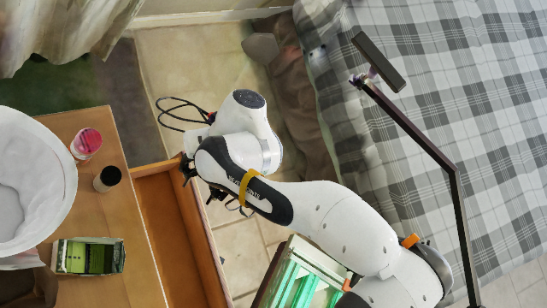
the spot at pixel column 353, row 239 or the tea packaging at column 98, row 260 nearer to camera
the spot at pixel column 353, row 239
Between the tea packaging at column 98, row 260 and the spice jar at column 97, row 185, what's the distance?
0.17 m
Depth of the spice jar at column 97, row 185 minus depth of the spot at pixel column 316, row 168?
-1.29 m
